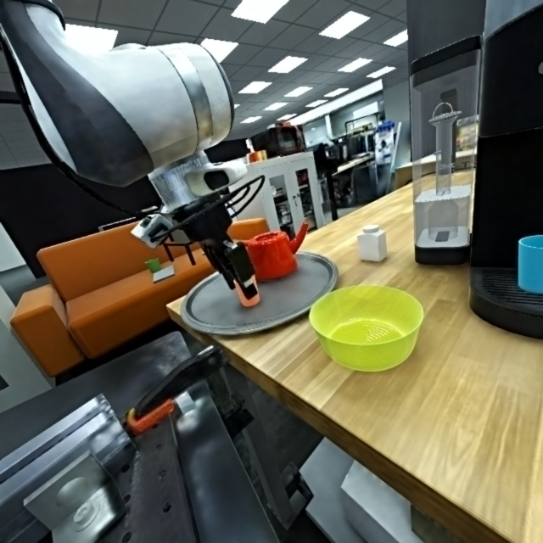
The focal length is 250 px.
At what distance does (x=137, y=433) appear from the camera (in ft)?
0.740

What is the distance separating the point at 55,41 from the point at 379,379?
15.17 inches

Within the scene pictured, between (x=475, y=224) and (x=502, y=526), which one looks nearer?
(x=502, y=526)

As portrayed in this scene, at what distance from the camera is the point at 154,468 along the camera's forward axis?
19.4 cm

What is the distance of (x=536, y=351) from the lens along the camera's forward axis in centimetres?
23.6

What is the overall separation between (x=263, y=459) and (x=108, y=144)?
2.390ft

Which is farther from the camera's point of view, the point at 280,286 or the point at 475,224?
the point at 280,286

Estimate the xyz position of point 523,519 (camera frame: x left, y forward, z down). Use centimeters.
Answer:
(-14.3, 14.1, 14.1)

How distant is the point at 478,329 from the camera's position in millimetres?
278

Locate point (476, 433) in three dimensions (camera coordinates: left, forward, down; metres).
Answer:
(-0.153, 0.186, 0.121)

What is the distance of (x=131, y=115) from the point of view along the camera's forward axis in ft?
0.663

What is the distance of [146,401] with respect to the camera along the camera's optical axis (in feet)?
0.775

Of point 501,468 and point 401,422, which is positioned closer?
point 501,468

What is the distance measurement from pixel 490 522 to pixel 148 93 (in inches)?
14.82

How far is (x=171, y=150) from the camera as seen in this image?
9.58 inches

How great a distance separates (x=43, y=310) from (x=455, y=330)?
1814 mm

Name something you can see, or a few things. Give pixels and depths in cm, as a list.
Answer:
- red teapot (276, 245): 51.3 cm
- water tank lid (417, 64): 34.0 cm
- white small bottle (373, 242): 49.2 cm
- yellow bowl (388, 336): 29.7 cm

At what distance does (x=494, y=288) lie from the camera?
0.290m
